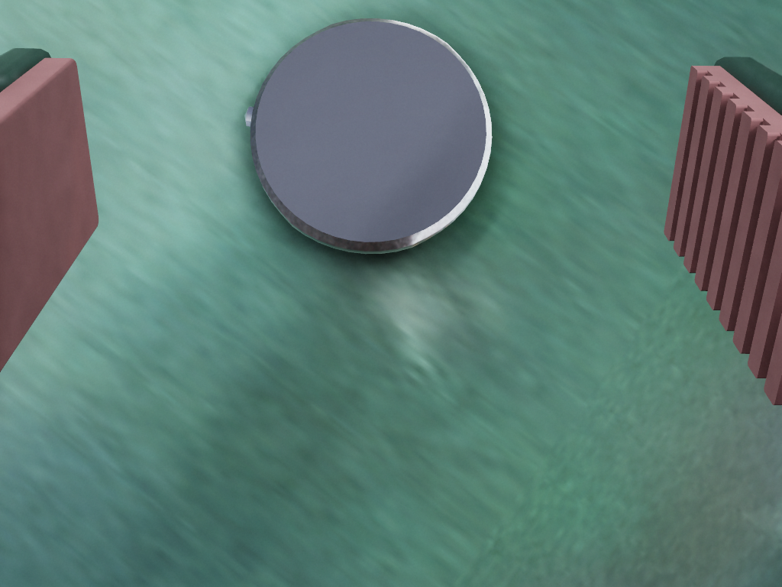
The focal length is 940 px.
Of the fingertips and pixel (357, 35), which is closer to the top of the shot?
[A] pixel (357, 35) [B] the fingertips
A

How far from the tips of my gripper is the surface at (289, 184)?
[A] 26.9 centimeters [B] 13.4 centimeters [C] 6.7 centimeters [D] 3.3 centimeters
C

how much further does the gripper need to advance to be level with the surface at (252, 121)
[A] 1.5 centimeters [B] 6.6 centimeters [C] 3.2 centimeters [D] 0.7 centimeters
B

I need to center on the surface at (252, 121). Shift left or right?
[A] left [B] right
A

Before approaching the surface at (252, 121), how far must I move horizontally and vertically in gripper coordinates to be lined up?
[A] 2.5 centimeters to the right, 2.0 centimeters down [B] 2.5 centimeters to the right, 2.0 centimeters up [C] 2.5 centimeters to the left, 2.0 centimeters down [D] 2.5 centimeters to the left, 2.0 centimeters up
C

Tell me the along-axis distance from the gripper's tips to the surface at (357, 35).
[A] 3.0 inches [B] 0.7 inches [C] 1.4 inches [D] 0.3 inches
A

